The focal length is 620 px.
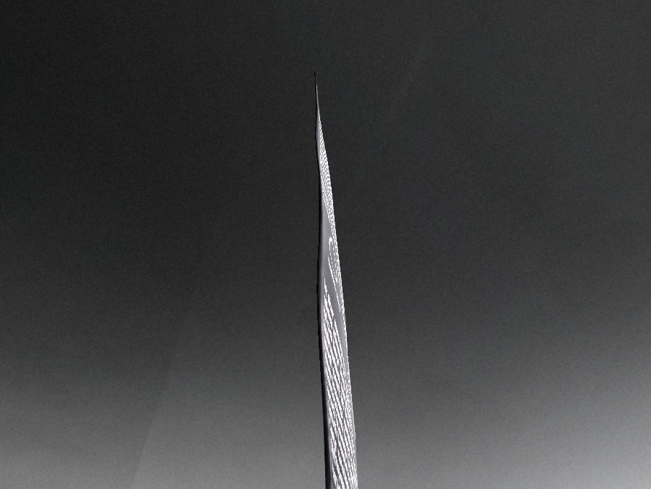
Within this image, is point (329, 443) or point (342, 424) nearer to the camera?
point (329, 443)

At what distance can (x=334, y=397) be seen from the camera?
0.337 feet

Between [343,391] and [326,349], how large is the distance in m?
0.014

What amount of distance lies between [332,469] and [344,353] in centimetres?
5.1

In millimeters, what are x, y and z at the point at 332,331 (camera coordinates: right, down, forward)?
(1, 16, 116)

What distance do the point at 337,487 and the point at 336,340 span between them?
0.038 m

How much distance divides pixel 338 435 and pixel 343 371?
0.086 ft

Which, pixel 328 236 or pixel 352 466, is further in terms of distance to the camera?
pixel 328 236

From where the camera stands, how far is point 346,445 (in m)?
0.104

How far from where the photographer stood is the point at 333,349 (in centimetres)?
11.3

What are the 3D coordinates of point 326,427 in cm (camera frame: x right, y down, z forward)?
(0.0, 2.3, 7.9)

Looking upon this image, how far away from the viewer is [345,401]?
0.115 metres

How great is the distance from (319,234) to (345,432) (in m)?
0.036

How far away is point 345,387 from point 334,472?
0.119 feet

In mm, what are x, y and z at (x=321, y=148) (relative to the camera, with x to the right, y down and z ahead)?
(-1, -27, 178)

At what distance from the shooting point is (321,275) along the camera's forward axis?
11.2 cm

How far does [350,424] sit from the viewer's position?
0.117 meters

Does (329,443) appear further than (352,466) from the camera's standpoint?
No

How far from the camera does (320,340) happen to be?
9.3 centimetres

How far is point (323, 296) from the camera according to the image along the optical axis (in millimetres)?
112

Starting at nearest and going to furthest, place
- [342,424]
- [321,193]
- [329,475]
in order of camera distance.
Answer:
1. [329,475]
2. [342,424]
3. [321,193]

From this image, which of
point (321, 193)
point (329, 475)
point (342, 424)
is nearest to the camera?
point (329, 475)

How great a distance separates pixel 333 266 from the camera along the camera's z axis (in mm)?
138
